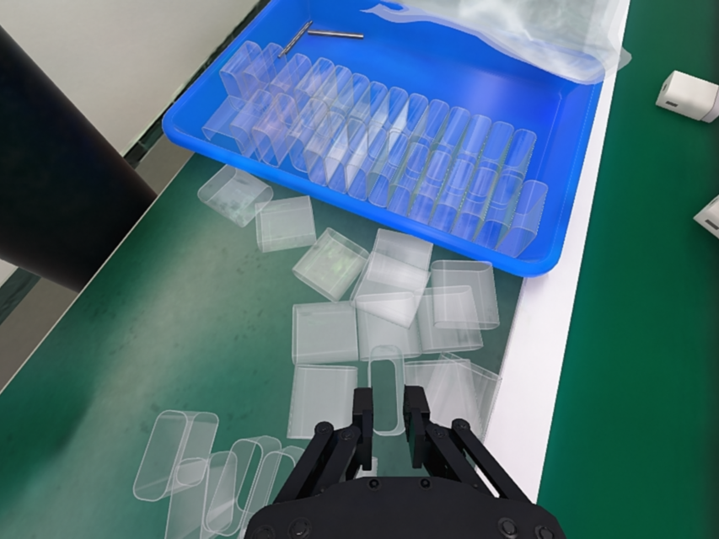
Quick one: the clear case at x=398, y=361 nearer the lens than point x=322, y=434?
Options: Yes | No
No
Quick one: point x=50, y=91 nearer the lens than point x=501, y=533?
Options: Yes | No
No
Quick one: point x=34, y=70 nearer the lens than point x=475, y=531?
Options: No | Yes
No
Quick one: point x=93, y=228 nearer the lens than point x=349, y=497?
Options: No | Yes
No
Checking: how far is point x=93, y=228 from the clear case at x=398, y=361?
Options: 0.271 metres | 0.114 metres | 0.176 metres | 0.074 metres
0.271 metres
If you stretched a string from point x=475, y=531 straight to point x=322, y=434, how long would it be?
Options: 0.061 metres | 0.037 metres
0.061 metres
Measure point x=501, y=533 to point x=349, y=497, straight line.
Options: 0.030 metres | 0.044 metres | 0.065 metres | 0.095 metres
0.044 metres
